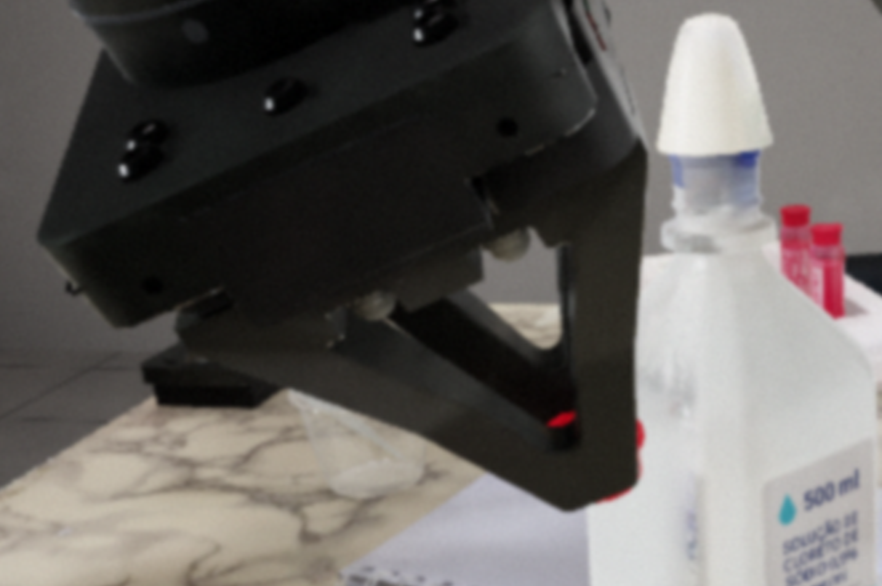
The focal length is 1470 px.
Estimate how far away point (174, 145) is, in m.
0.17
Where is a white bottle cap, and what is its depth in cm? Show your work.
Location: (707, 73)
Endpoints: (715, 13), (715, 153)
Size in the image = 153 − 13 = 140 px
True size ≈ 3.1 cm
Distance from the camera = focal length × true size / size in the image = 1470 × 3.1 / 140 = 32.5 cm
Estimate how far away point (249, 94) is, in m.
0.17
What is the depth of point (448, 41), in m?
0.16
